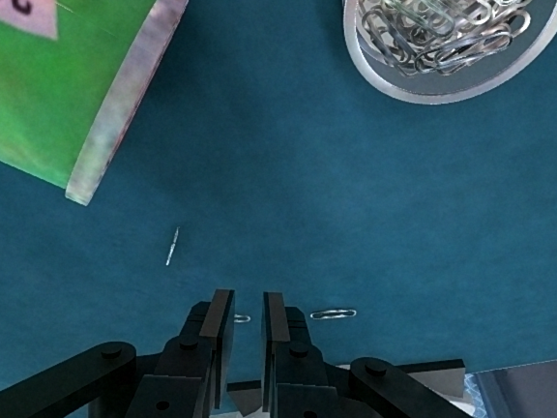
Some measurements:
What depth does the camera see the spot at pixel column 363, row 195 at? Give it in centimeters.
20.4 cm

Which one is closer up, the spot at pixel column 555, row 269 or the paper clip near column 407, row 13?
The paper clip near column 407, row 13

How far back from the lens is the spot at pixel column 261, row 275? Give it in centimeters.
24.1 cm

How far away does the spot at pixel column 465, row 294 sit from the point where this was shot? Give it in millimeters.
256 mm

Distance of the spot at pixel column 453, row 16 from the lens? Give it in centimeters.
13.2 cm

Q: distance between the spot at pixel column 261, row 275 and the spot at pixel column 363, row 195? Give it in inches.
3.0 in

